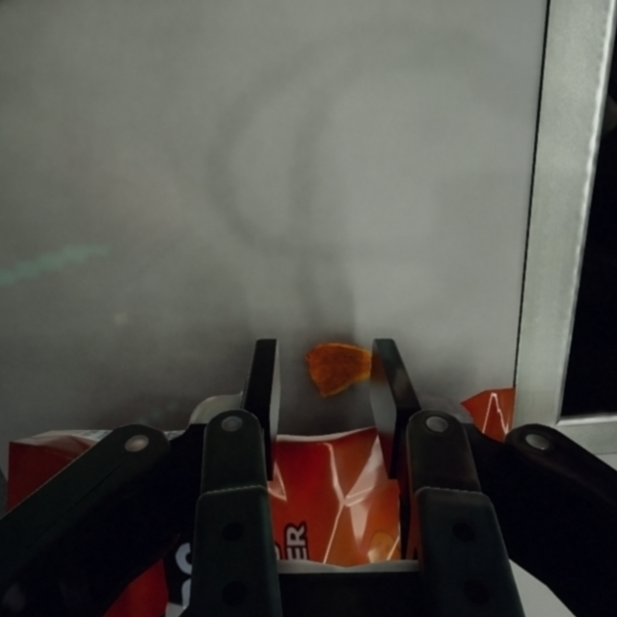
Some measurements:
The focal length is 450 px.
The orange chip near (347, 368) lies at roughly 0.16 m from the camera.
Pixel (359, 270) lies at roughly 0.14 m from the camera.
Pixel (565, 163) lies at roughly 0.13 m from the camera.
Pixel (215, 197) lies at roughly 0.13 m from the camera.
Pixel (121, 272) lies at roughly 0.14 m from the camera.
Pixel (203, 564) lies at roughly 0.06 m from the camera.
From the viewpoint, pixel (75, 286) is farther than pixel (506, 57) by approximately 0.03 m.
